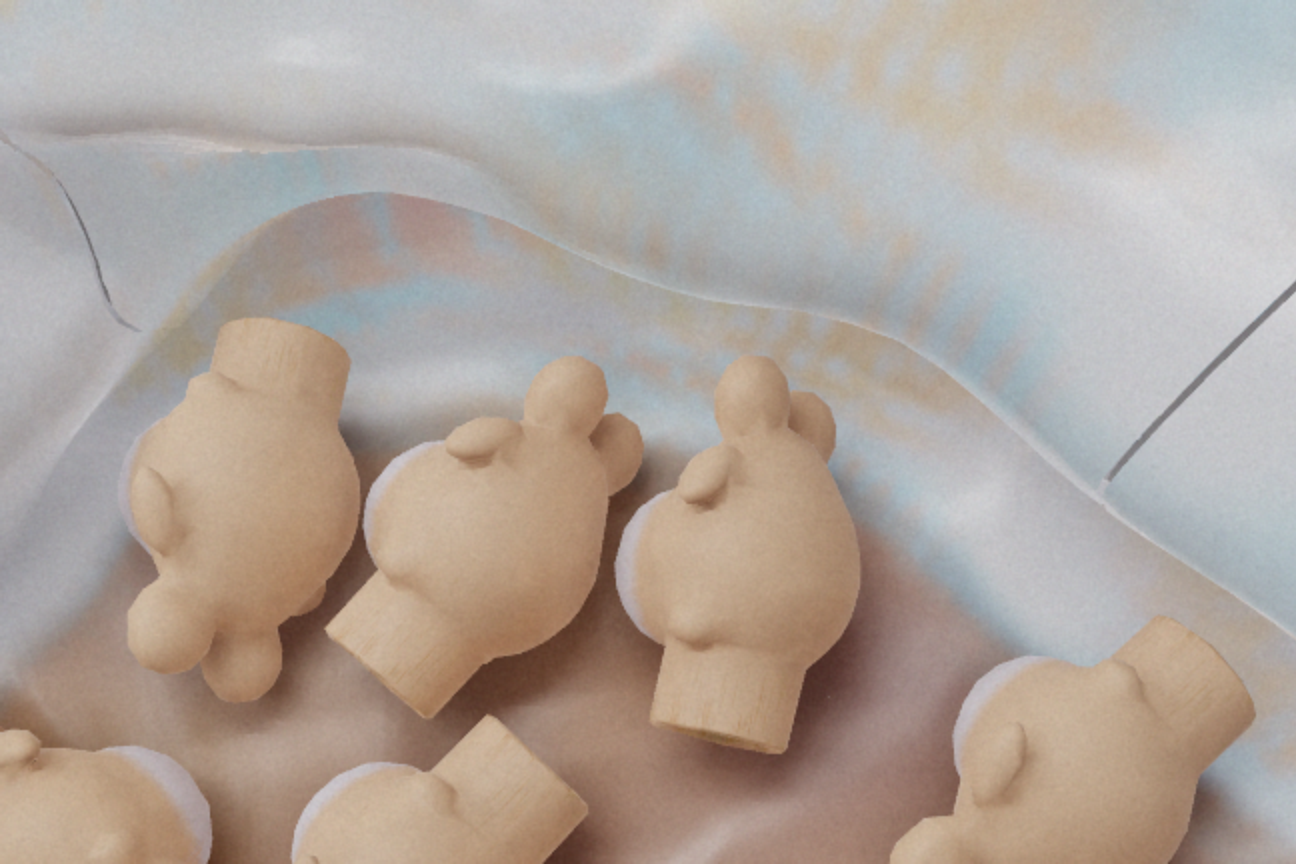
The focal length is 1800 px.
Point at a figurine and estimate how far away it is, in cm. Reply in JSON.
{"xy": [247, 519], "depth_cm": 21.2}
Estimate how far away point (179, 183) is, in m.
0.217
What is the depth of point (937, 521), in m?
0.234
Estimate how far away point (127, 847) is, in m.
0.200
